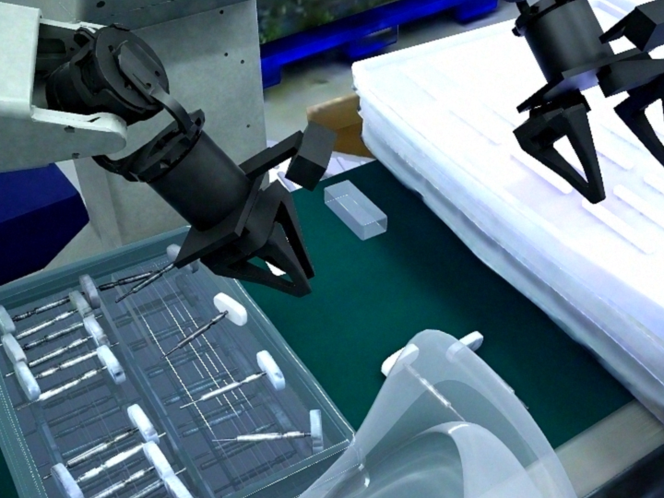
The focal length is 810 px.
<question>Distance from pixel 599,8 to the rounded block located at 92,293? Use centimetres. A rough figure will do.</question>
<answer>75 cm</answer>
<question>Find the distance between pixel 581,150 and the camera. Use centimetres. A rough figure will do.</question>
<answer>62 cm</answer>
<question>Please determine how far apart pixel 131,278 and pixel 290,171 are. Use centimetres. A rough figure will do.</question>
<answer>24 cm</answer>
